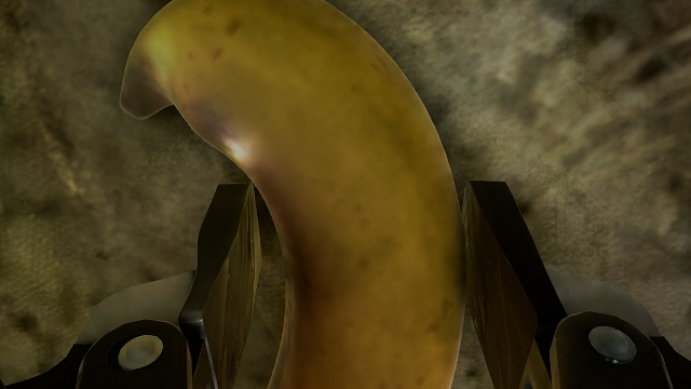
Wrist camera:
How far off is pixel (324, 168) from whoever took this picture, in cm?
7.7
Camera distance of the banana at pixel (342, 254), in cm?
7.9
What's the distance to pixel (341, 330) from the camera position, in cm?
8.2
Can you measure pixel (341, 330) to pixel (193, 314), in cm?
2.5
